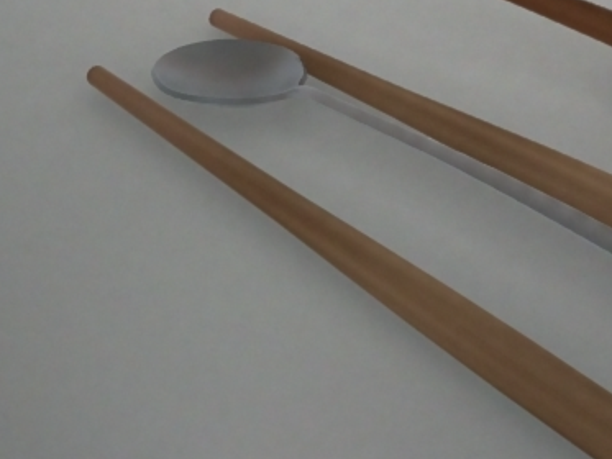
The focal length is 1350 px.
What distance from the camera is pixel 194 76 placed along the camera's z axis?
294mm

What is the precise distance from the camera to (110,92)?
281 millimetres

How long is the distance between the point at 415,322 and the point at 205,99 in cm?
8.3

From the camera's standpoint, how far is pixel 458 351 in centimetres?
20.6

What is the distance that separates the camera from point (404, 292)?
0.21m

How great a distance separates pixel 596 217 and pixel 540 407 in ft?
0.17

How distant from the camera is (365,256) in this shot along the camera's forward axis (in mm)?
222

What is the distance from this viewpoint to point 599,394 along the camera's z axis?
0.19 metres

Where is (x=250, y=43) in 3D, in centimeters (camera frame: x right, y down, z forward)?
(-1.2, -4.1, 30.1)

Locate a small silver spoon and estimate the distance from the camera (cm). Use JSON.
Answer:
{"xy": [261, 71], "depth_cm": 29.5}

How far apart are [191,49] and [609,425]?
14.9 cm

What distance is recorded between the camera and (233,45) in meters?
0.30

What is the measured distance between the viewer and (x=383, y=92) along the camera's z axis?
0.28 m

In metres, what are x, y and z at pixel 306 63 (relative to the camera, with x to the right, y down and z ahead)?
(0.000, -0.036, 0.294)
